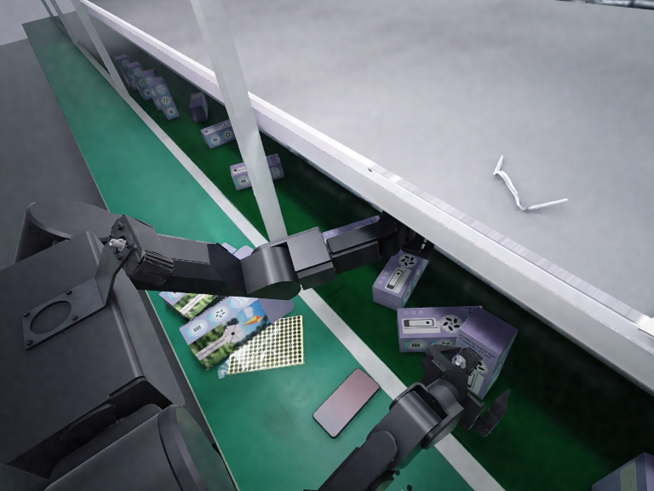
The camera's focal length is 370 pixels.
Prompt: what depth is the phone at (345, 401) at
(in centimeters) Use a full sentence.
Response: The depth of the phone at (345, 401) is 77.8 cm.

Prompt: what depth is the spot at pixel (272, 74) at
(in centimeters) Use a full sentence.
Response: The depth of the spot at pixel (272, 74) is 79.7 cm.

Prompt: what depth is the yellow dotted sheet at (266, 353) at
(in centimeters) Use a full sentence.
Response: The depth of the yellow dotted sheet at (266, 353) is 89.3 cm.

